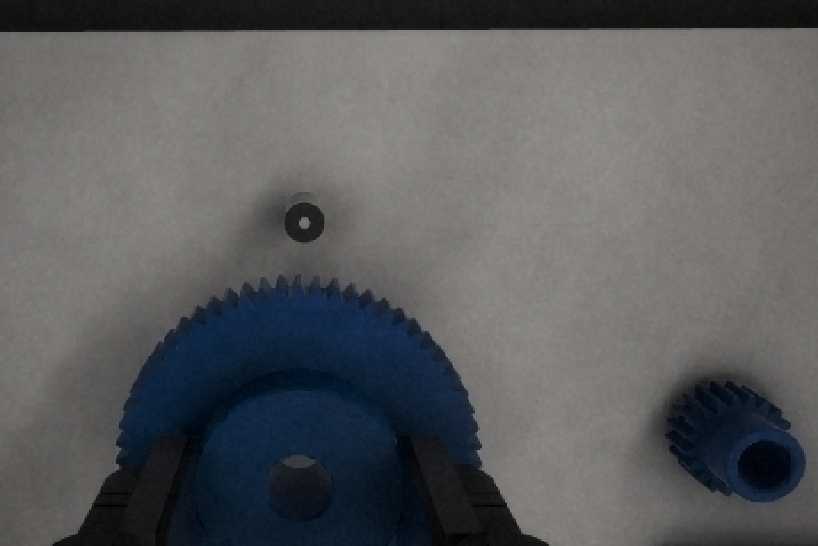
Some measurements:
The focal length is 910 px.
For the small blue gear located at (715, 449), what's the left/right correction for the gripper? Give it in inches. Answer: For the small blue gear located at (715, 449): 3.3 inches to the right.
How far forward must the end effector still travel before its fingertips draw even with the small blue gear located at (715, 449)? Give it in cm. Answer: Approx. 3.4 centimeters.
